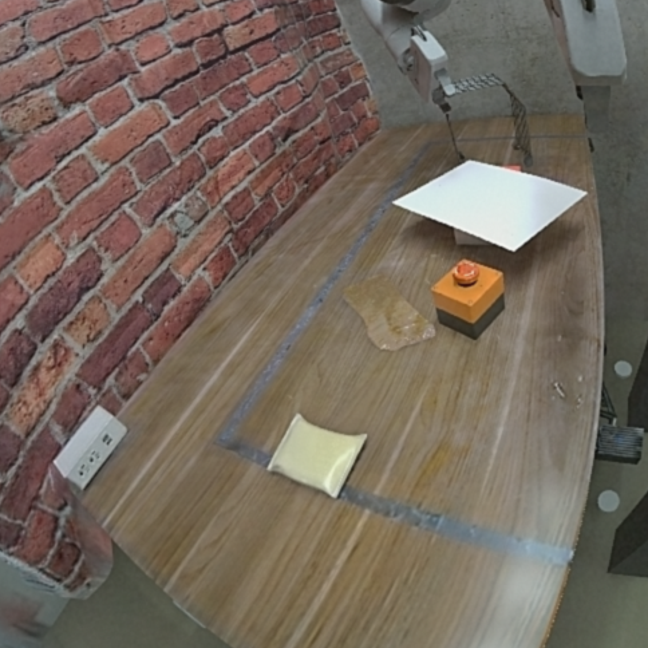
How far away from the viewer does the white paper seen at (477, 186) sit?

65 centimeters

Tell me the distance from the camera to the white box seen at (106, 433).

58 centimeters

Tell me the distance from the viewpoint to the brownish clear adhesive wrap seen at (372, 301).

65 centimeters

How far apart, point to point, are the point at (554, 475) and the white box seen at (106, 433)?

64 centimeters

